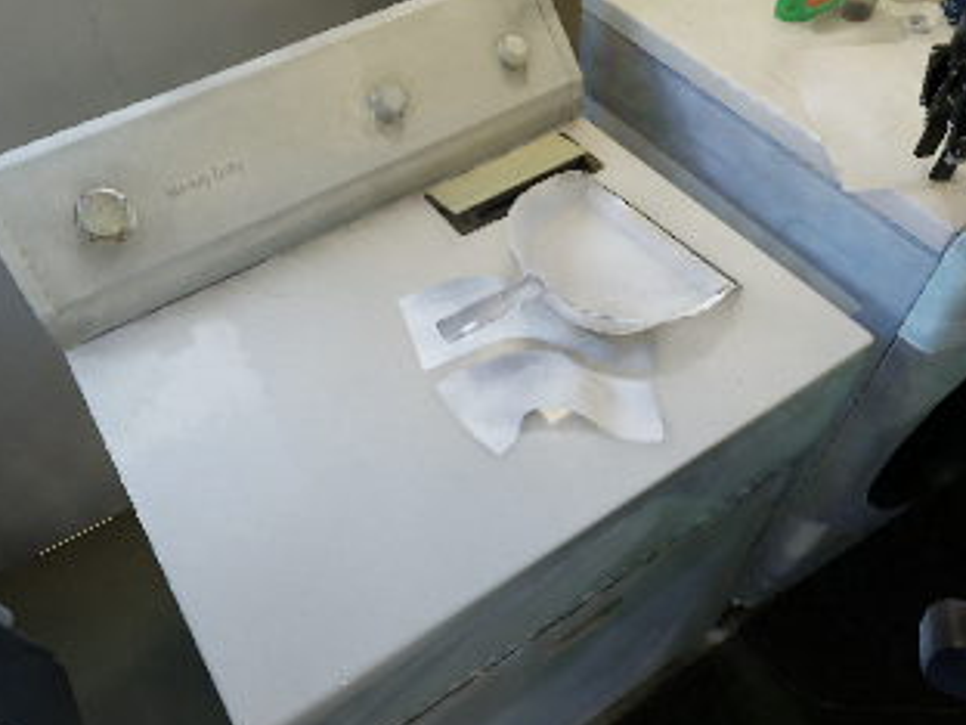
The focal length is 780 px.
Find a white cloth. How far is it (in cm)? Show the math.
Position in the image: (530, 376)
Edge pixels: (446, 405), (653, 392)
Apparent size = sqrt((653 - 446)**2 + (405 - 392)**2) = 207 px
Real size ~ 21.4 cm
Distance from the camera = focal length * real size / apparent size = 780 * 21.4 / 207 = 80.6 cm
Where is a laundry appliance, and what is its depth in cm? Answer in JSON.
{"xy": [481, 717], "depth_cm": 96.7}
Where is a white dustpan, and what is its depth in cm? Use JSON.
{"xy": [561, 215], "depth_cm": 95.3}
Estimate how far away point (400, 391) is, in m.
0.817
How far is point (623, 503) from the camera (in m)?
0.731
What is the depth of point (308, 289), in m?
0.911
